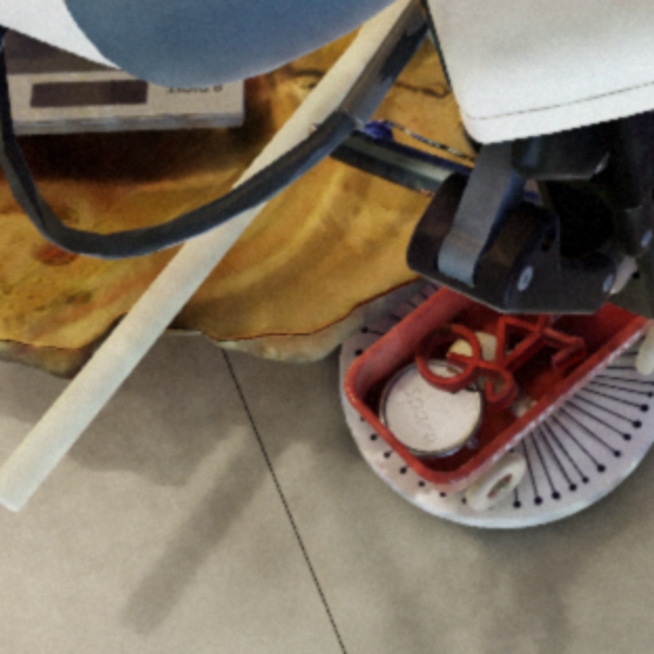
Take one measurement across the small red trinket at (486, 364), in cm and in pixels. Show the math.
Real span: about 4.9 cm
Opposite edges: (421, 375), (586, 349)
Apparent span = sqrt((586 - 421)^2 + (375 - 349)^2) = 167 px
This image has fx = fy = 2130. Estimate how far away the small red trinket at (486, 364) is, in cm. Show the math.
Distance = focal length * real span / apparent span = 2130 * 4.9 / 167 = 62.5 cm
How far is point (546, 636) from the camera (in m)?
0.635
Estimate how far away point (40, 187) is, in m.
0.685
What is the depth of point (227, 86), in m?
0.676
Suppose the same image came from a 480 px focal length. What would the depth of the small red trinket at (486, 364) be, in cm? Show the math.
Distance = focal length * real span / apparent span = 480 * 4.9 / 167 = 14.1 cm
